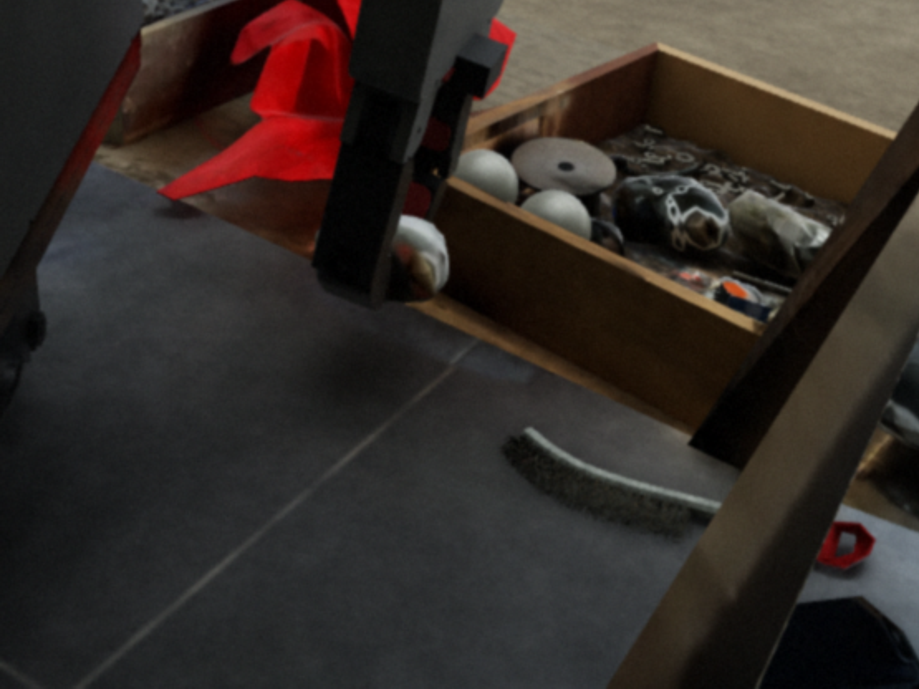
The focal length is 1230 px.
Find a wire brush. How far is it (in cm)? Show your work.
Pixel: (542, 454)
Edges: (501, 451), (687, 525)
Apparent size = sqrt((687 - 501)^2 + (525 - 451)^2) = 200 px
Physical size ≈ 13.2 cm
Distance from the camera = focal length * physical size / apparent size = 1230 * 13.2 / 200 = 81.2 cm
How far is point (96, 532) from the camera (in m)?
0.723
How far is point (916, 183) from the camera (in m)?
0.687
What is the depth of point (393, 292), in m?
0.849
